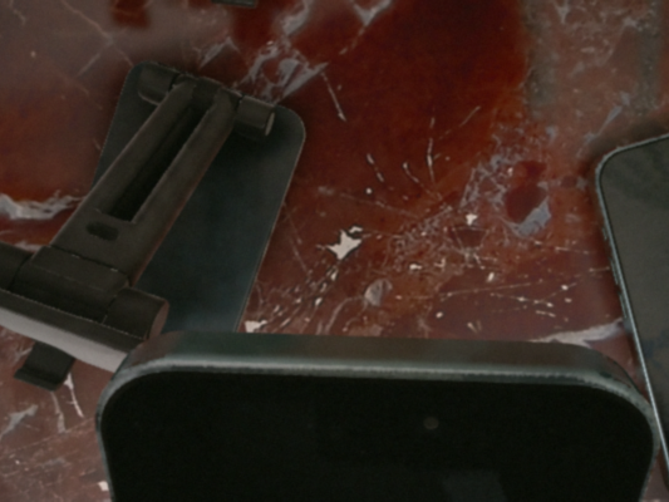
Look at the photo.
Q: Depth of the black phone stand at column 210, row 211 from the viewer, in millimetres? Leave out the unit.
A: 217
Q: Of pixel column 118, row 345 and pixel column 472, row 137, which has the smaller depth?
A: pixel column 118, row 345
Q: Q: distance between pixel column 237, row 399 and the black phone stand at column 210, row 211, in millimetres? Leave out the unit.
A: 156
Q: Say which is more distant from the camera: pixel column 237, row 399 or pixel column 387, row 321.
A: pixel column 387, row 321
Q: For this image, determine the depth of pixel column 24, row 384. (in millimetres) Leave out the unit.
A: 233
